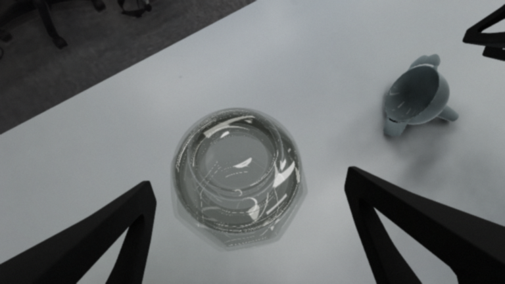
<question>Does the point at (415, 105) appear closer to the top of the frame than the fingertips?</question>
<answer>Yes.</answer>
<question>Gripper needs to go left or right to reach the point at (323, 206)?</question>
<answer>The answer is right.</answer>
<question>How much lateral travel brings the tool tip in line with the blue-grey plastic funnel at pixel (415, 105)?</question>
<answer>It comes to 251 mm right.</answer>
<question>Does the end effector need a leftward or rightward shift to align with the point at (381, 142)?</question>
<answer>It's right for the point at (381, 142).</answer>
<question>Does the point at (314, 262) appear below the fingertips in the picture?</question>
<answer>Yes.</answer>
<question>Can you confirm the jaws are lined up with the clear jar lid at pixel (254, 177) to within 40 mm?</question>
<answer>yes</answer>
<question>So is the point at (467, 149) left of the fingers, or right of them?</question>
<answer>Right!</answer>
